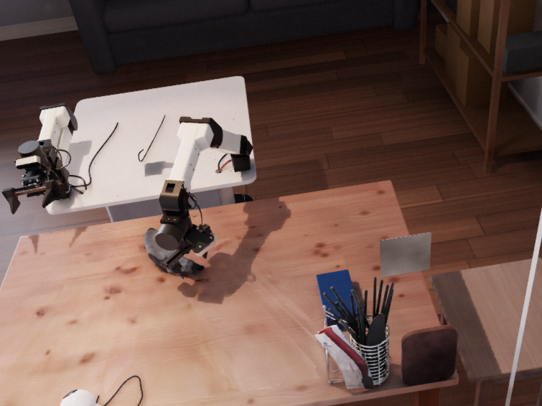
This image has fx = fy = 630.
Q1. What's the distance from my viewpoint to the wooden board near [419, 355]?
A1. 1.33 metres.

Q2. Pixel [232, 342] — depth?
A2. 1.56 metres.

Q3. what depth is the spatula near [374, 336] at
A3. 1.31 metres.

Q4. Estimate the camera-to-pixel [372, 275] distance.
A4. 1.67 metres.

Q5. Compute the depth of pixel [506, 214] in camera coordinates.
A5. 2.84 metres.

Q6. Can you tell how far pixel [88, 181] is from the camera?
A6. 2.14 metres.

